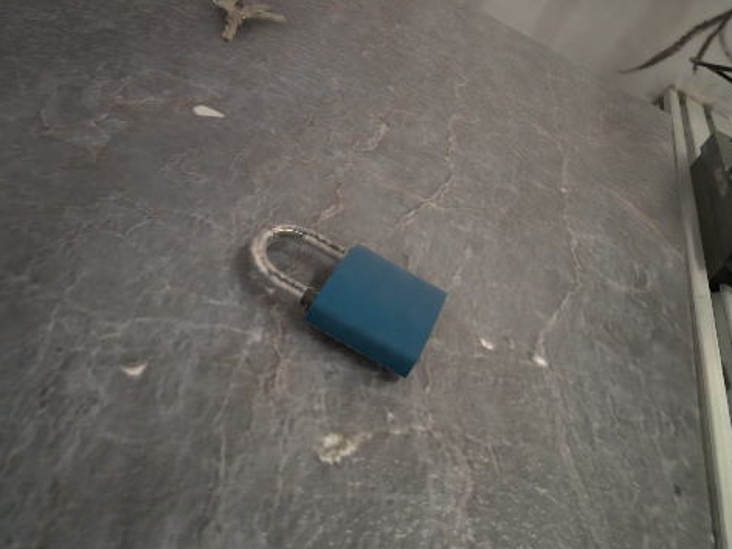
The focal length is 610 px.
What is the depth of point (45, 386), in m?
0.136
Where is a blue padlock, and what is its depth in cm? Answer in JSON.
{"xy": [352, 296], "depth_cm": 17.6}
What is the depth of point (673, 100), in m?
0.611
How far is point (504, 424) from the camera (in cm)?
18.3
